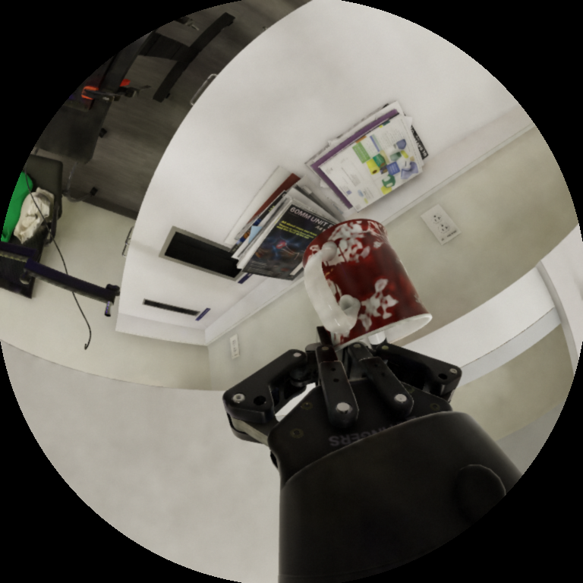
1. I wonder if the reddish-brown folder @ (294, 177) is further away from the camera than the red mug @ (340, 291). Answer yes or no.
Yes
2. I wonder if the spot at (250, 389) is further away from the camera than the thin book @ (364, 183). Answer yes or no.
No
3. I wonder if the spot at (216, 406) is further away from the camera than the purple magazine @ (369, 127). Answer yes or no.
No
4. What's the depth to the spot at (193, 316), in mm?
About 1054 mm from the camera.
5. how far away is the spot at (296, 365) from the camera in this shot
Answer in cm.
The depth is 11.1 cm.
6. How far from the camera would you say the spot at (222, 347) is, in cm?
Maybe 108.9 cm.
